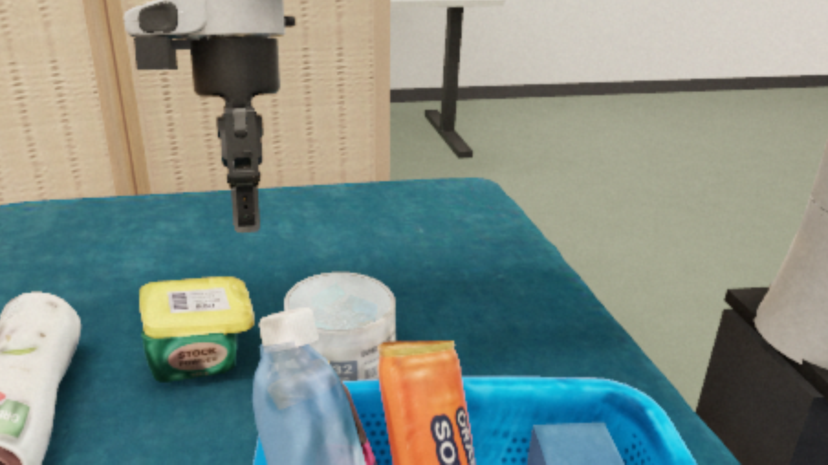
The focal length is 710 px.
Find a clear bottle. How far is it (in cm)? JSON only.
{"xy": [299, 414], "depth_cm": 39.1}
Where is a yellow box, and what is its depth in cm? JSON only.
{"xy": [180, 337], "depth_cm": 59.9}
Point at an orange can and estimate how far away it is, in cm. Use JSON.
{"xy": [418, 436], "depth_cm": 44.1}
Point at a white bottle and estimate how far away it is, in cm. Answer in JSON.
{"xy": [41, 332], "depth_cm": 58.6}
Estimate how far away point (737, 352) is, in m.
0.729
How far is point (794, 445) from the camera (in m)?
0.651
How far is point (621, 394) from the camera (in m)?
0.498
